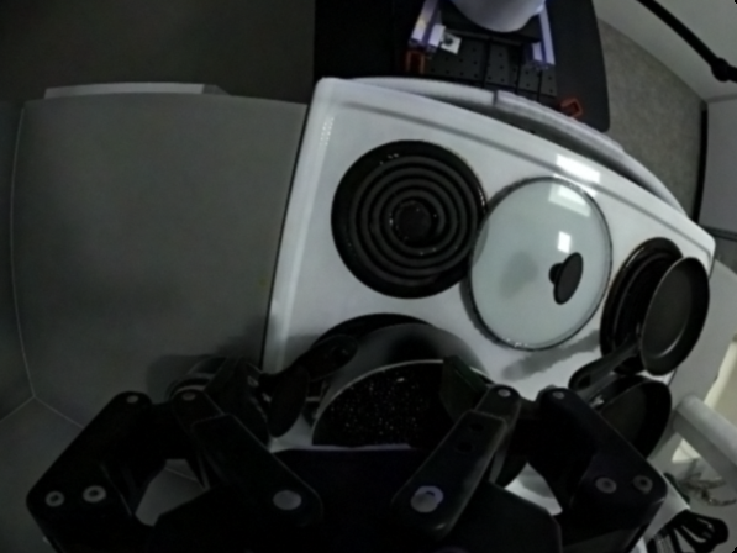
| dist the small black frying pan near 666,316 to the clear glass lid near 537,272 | 31.8 cm |
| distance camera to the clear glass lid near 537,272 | 37.2 cm |
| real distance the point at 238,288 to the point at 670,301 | 68.1 cm |
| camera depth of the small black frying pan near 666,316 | 41.2 cm |
